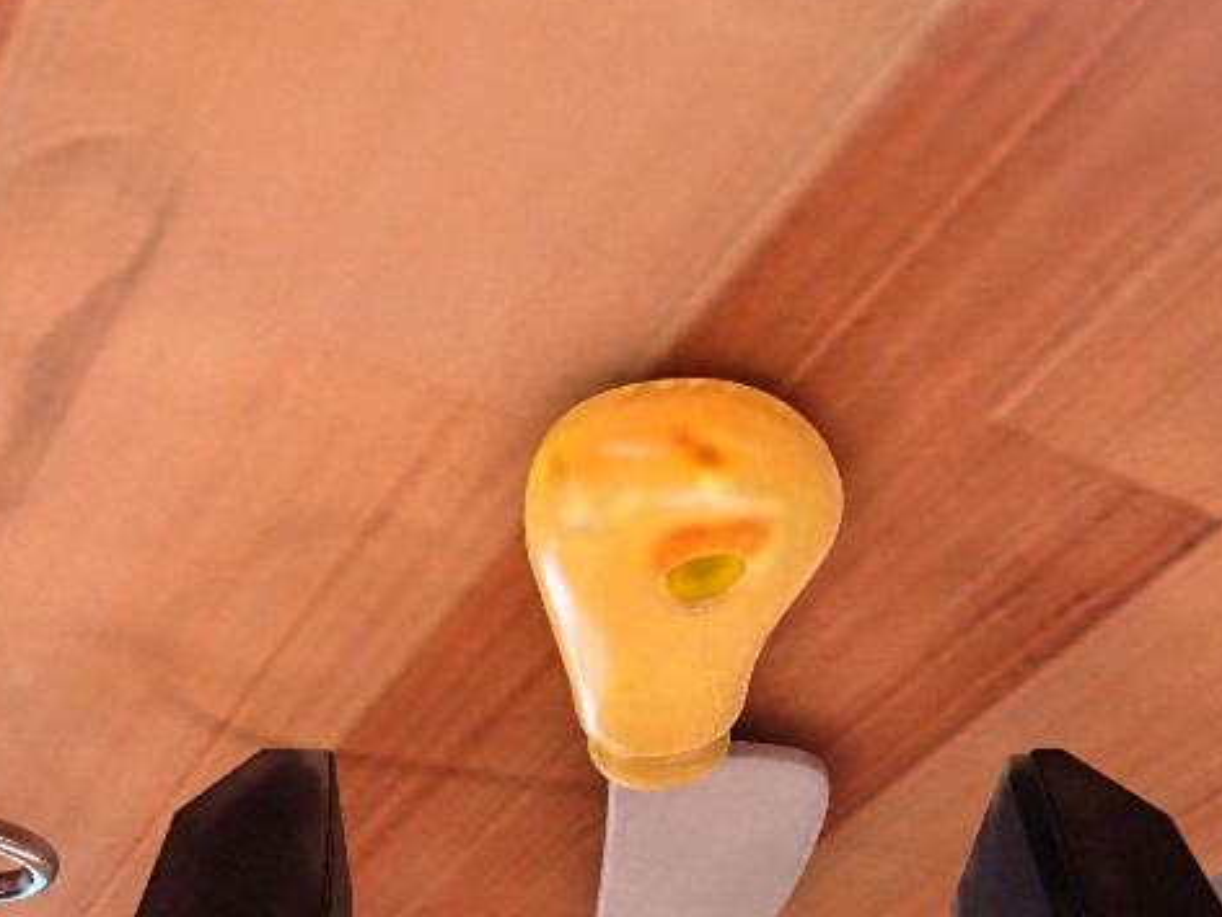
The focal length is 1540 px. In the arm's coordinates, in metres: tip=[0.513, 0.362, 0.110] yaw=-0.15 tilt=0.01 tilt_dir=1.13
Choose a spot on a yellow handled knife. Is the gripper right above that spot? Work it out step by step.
Yellow handled knife: at (697, 532)
Spot straight below the gripper: (641, 602)
Error right in the picture: about 0.004 m
Error up in the picture: about 0.009 m
Picture right, in the arm's axes = (cos(yaw), sin(yaw)) = (cos(-0.15), sin(-0.15)) = (0.989, -0.149)
Picture up, in the arm's axes = (-sin(yaw), cos(yaw)) = (0.149, 0.989)
Move = error right * picture right + error up * picture up = 0.004 * (0.989, -0.149) + 0.009 * (0.149, 0.989) = (0.005, 0.008) m
Target = tip + move = (0.513, 0.362) + (0.005, 0.008) = (0.518, 0.370) m
Distance to move = sqrt(0.005^2 + 0.008^2) = 0.009 m
Lined up (within 0.02 m)? 0.009 < 0.02, so yes
